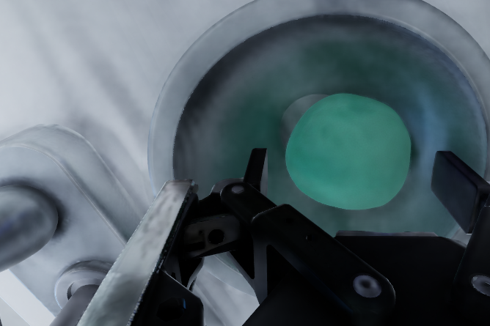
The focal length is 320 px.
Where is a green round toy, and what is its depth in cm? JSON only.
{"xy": [321, 149], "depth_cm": 15.3}
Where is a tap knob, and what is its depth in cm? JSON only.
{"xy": [27, 226], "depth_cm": 11.6}
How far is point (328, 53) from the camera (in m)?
0.17
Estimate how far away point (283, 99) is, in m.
0.20
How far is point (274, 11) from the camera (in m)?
0.12
